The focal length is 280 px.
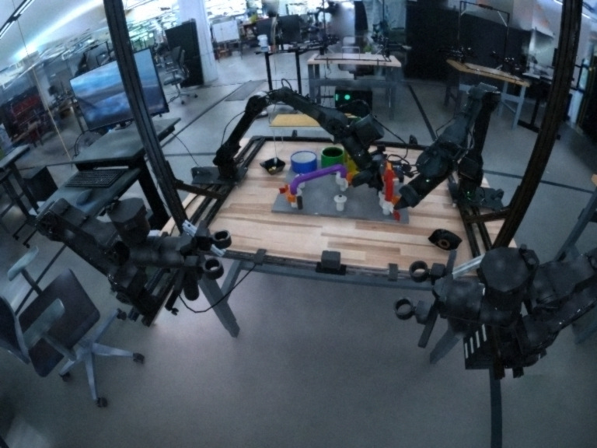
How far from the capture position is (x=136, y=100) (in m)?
0.513

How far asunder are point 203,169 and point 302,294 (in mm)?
936

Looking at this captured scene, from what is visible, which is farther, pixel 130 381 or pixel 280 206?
pixel 130 381

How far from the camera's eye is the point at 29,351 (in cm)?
79.6

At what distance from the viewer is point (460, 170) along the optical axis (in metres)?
0.819

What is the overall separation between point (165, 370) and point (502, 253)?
1605mm

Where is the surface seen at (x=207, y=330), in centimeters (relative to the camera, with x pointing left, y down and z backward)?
(52.3, 61.7, -146.9)

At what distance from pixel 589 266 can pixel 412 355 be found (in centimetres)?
121.8

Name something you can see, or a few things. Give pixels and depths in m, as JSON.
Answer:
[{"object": "black open container", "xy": [277, 164], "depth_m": 1.137}, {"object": "long bent purple pipe", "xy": [296, 183], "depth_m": 0.856}, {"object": "black shallow dish", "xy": [455, 240], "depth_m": 0.747}, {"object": "chair", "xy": [41, 327], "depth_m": 0.699}, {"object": "keyboard", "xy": [112, 176], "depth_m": 1.107}]

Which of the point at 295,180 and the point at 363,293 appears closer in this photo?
the point at 295,180

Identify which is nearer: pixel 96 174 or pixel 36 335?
pixel 36 335

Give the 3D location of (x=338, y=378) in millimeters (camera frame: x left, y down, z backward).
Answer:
(-198, 763, -1223)

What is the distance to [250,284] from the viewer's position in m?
1.707

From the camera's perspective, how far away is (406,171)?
27.04 inches

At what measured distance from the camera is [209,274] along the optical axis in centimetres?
40.9

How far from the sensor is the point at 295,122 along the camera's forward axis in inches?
43.20

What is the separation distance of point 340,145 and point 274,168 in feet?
1.153

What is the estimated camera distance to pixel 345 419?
1.060m
